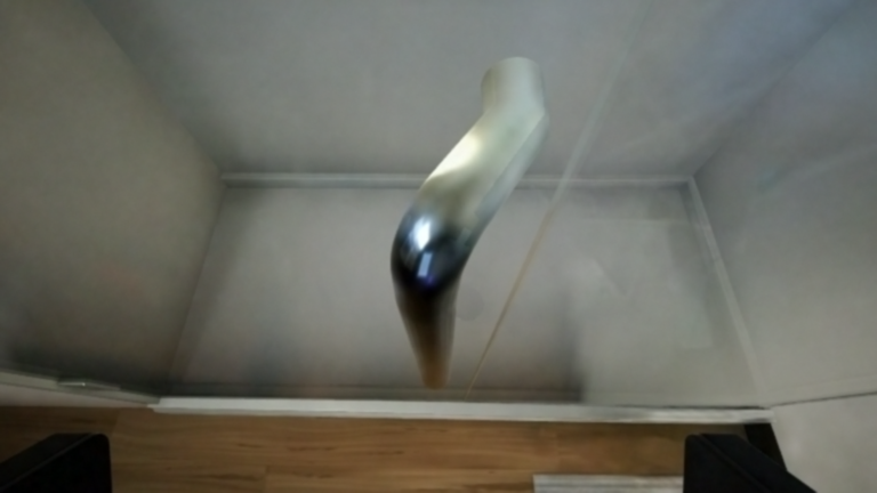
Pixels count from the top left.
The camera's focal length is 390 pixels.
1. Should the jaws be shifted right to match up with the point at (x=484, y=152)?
yep
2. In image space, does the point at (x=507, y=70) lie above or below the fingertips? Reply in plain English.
In the picture, the point at (x=507, y=70) is above the fingertips.
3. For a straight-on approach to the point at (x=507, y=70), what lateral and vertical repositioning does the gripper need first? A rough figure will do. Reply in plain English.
3 centimetres to the right and 8 centimetres up, roughly.
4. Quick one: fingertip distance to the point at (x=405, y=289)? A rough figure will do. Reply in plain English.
It measures 3 centimetres.
